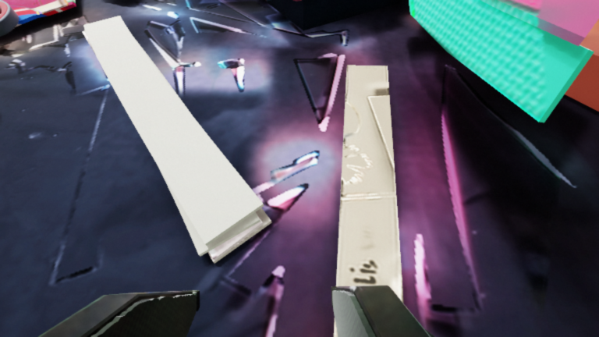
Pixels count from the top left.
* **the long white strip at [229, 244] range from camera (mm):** 120
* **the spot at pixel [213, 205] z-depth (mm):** 123
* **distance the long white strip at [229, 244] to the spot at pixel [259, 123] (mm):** 84
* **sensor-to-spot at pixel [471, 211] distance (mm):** 134
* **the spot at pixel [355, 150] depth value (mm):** 154
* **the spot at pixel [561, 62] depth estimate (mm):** 98
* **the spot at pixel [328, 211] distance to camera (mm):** 135
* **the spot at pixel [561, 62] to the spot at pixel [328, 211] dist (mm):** 112
